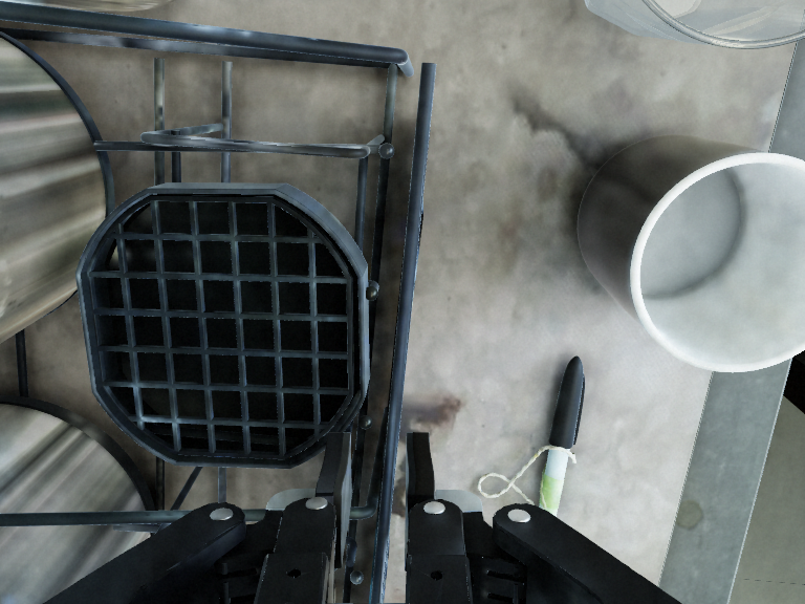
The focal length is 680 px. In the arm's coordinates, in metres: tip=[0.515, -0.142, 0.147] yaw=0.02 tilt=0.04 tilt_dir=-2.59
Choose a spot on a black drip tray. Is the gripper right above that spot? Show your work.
Black drip tray: at (137, 421)
Going straight down, the gripper lands at: (391, 374)
Offset right in the picture ≈ -0.097 m
Offset up in the picture ≈ -0.017 m
Picture right, in the arm's axes = (cos(yaw), sin(yaw)) = (cos(0.02), sin(0.02)) = (1.000, 0.020)
Picture up, in the arm's axes = (-sin(yaw), cos(yaw)) = (-0.020, 1.000)
Move = offset right × picture right + offset up × picture up = -0.097 × (1.000, 0.020) + (-0.017) × (-0.020, 1.000) = (-0.097, -0.019) m
Goal = tip + move = (0.515, -0.142) + (-0.097, -0.019) = (0.418, -0.161) m
Distance to move = √((-0.097)² + (-0.019)²) = 0.099 m
Lined up (within 0.02 m)? 0.099 ≥ 0.02, so no
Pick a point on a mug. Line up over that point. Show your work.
Mug: at (731, 220)
Going straight down, the gripper lands at: (391, 374)
Offset right in the picture ≈ 0.160 m
Offset up in the picture ≈ 0.045 m
Picture right, in the arm's axes = (cos(yaw), sin(yaw)) = (cos(0.02), sin(0.02)) = (1.000, 0.020)
Picture up, in the arm's axes = (-sin(yaw), cos(yaw)) = (-0.020, 1.000)
Move = offset right × picture right + offset up × picture up = 0.160 × (1.000, 0.020) + 0.045 × (-0.020, 1.000) = (0.159, 0.048) m
Goal = tip + move = (0.515, -0.142) + (0.159, 0.048) = (0.674, -0.094) m
Distance to move = √(0.159² + 0.048²) = 0.166 m
Lined up to begin with (within 0.02 m)? 0.166 ≥ 0.02, so no
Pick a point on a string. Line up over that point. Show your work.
String: at (555, 448)
Going straight down, the gripper lands at: (391, 374)
Offset right in the picture ≈ 0.082 m
Offset up in the picture ≈ -0.078 m
Picture right, in the arm's axes = (cos(yaw), sin(yaw)) = (cos(0.02), sin(0.02)) = (1.000, 0.020)
Picture up, in the arm's axes = (-sin(yaw), cos(yaw)) = (-0.020, 1.000)
Move = offset right × picture right + offset up × picture up = 0.082 × (1.000, 0.020) + (-0.078) × (-0.020, 1.000) = (0.084, -0.076) m
Goal = tip + move = (0.515, -0.142) + (0.084, -0.076) = (0.599, -0.218) m
Distance to move = √(0.084² + (-0.076)²) = 0.113 m
Lined up to begin with (within 0.02 m)? 0.113 ≥ 0.02, so no
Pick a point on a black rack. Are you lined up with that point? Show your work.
Black rack: at (259, 50)
Going straight down, the gripper lands at: (391, 374)
Offset right in the picture ≈ -0.066 m
Offset up in the picture ≈ 0.122 m
Picture right, in the arm's axes = (cos(yaw), sin(yaw)) = (cos(0.02), sin(0.02)) = (1.000, 0.020)
Picture up, in the arm's axes = (-sin(yaw), cos(yaw)) = (-0.020, 1.000)
Move = offset right × picture right + offset up × picture up = -0.066 × (1.000, 0.020) + 0.122 × (-0.020, 1.000) = (-0.068, 0.121) m
Goal = tip + move = (0.515, -0.142) + (-0.068, 0.121) = (0.447, -0.021) m
Distance to move = √((-0.068)² + 0.121²) = 0.139 m
Lined up (within 0.02 m)? 0.139 ≥ 0.02, so no
